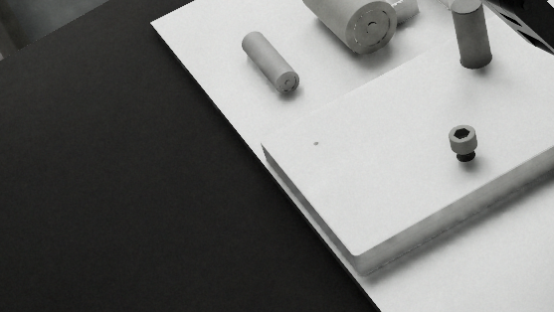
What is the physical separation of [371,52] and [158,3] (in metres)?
0.174

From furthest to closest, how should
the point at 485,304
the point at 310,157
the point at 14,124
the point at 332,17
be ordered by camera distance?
the point at 14,124 > the point at 332,17 > the point at 310,157 > the point at 485,304

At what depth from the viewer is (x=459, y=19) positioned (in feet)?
1.968

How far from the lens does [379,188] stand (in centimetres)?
57.2

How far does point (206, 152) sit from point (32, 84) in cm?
15.2

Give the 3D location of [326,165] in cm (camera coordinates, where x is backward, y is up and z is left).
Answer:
(-59.4, -0.5, -2.5)

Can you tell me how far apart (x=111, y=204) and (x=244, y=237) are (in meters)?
0.086

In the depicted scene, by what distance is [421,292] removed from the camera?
1.761 ft

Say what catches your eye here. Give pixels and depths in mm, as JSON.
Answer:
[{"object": "thin gray cylinder", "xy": [278, 74], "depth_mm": 658}, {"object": "thick gray cylinder", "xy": [360, 14], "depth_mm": 655}, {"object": "dark gray cylinder", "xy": [475, 30], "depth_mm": 603}, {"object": "socket head screw", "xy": [463, 135], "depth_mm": 569}]

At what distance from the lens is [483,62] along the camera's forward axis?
61.7 centimetres

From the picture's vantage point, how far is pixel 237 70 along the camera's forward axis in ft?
2.276

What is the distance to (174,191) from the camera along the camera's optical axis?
2.100 ft

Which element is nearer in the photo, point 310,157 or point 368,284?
point 368,284

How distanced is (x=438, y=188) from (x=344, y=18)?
0.137 m

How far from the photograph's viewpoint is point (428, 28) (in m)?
0.676

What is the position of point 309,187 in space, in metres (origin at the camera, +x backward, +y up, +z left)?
(-0.585, -0.015, -0.016)

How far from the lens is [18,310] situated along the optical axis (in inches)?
23.79

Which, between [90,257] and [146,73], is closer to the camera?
[90,257]
